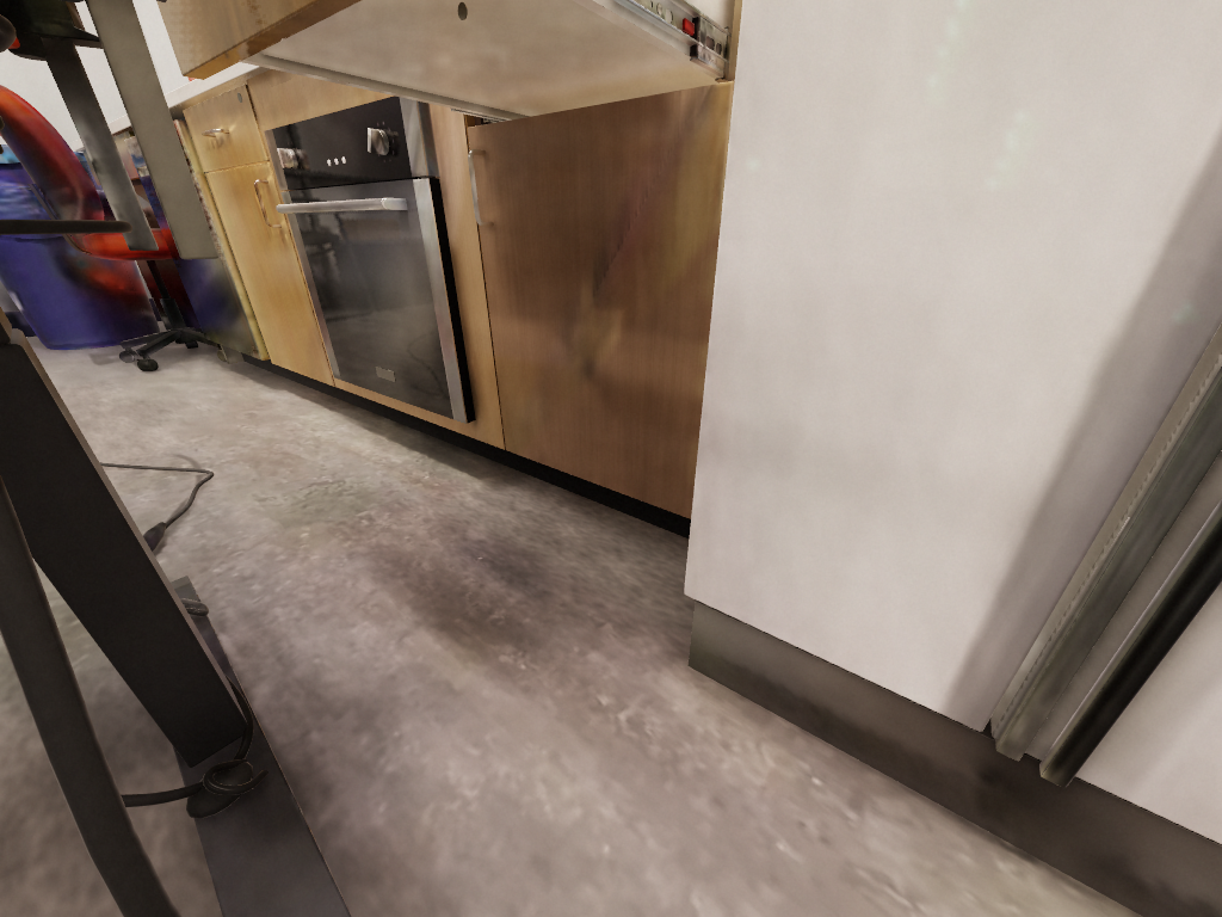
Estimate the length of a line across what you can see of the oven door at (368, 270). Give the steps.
Real size ≈ 46.0 cm
Endpoints: (356, 185), (388, 396)
Size in the image = √((388 − 356)² + (396 − 185)²) = 213 px
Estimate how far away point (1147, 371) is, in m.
0.274
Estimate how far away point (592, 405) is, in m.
0.800
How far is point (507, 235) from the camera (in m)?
0.769
